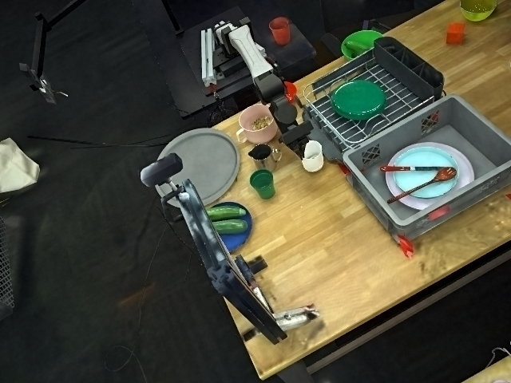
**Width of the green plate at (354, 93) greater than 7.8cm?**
Yes.

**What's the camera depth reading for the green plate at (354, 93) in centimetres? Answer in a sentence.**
Measured from the camera, the green plate at (354, 93) is 147cm away.

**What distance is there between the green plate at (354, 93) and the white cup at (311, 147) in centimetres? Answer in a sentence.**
A straight line from the green plate at (354, 93) to the white cup at (311, 147) would be 23cm long.

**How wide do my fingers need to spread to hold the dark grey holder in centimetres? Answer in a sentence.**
The breadth of the dark grey holder is about 10cm.

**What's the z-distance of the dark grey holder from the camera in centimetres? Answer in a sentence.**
The range from the camera to the dark grey holder is 140cm.

